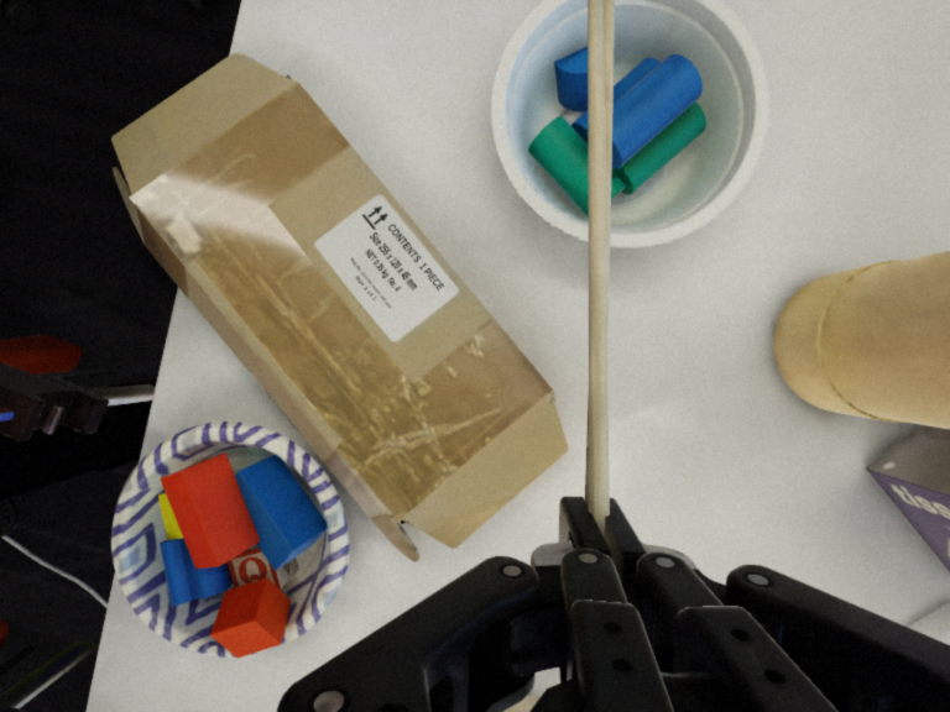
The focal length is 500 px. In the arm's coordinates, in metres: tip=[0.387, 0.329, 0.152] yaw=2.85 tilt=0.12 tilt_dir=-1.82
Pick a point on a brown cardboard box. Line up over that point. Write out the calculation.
Brown cardboard box: pixel (466, 424)
Spot straight below the gripper: (542, 442)
Offset right in the picture ~ -0.045 m
Offset up in the picture ~ 0.011 m
Picture right, in the arm's axes = (cos(yaw), sin(yaw)) = (cos(2.85), sin(2.85)) = (-0.958, 0.287)
Picture up, in the arm's axes = (-sin(yaw), cos(yaw)) = (-0.287, -0.958)
Move = offset right * picture right + offset up * picture up = -0.045 * (-0.958, 0.287) + 0.011 * (-0.287, -0.958) = (0.040, -0.023) m
Target = tip + move = (0.387, 0.329) + (0.040, -0.023) = (0.427, 0.306) m
Distance to move = sqrt(0.040**2 + (-0.023)**2) = 0.046 m
Already lined up (within 0.02 m)? 0.046 >= 0.02, so no
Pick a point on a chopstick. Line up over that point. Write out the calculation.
Chopstick: pixel (596, 36)
Spot straight below the gripper: (542, 442)
Offset right in the picture ~ -0.002 m
Offset up in the picture ~ 0.152 m
Picture right, in the arm's axes = (cos(yaw), sin(yaw)) = (cos(2.85), sin(2.85)) = (-0.958, 0.287)
Picture up, in the arm's axes = (-sin(yaw), cos(yaw)) = (-0.287, -0.958)
Move = offset right * picture right + offset up * picture up = -0.002 * (-0.958, 0.287) + 0.152 * (-0.287, -0.958) = (-0.042, -0.146) m
Target = tip + move = (0.387, 0.329) + (-0.042, -0.146) = (0.345, 0.183) m
Distance to move = sqrt((-0.042)**2 + (-0.146)**2) = 0.152 m
Already lined up (within 0.02 m)? 0.152 >= 0.02, so no
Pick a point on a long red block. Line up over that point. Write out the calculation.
Long red block: pixel (225, 534)
Spot straight below the gripper: (542, 442)
Offset right in the picture ~ -0.187 m
Offset up in the picture ~ -0.058 m
Picture right, in the arm's axes = (cos(yaw), sin(yaw)) = (cos(2.85), sin(2.85)) = (-0.958, 0.287)
Picture up, in the arm's axes = (-sin(yaw), cos(yaw)) = (-0.287, -0.958)
Move = offset right * picture right + offset up * picture up = -0.187 * (-0.958, 0.287) + (-0.058) * (-0.287, -0.958) = (0.196, 0.002) m
Target = tip + move = (0.387, 0.329) + (0.196, 0.002) = (0.583, 0.331) m
Distance to move = sqrt(0.196**2 + 0.002**2) = 0.196 m
Already lined up (within 0.02 m)? 0.196 >= 0.02, so no
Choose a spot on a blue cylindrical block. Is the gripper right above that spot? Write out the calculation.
Blue cylindrical block: pixel (647, 109)
Spot straight below the gripper: (542, 442)
Offset right in the picture ~ 0.053 m
Offset up in the picture ~ 0.190 m
Picture right, in the arm's axes = (cos(yaw), sin(yaw)) = (cos(2.85), sin(2.85)) = (-0.958, 0.287)
Picture up, in the arm's axes = (-sin(yaw), cos(yaw)) = (-0.287, -0.958)
Move = offset right * picture right + offset up * picture up = 0.053 * (-0.958, 0.287) + 0.190 * (-0.287, -0.958) = (-0.105, -0.167) m
Target = tip + move = (0.387, 0.329) + (-0.105, -0.167) = (0.282, 0.162) m
Distance to move = sqrt((-0.105)**2 + (-0.167)**2) = 0.197 m
Lined up (within 0.02 m)? 0.197 >= 0.02, so no
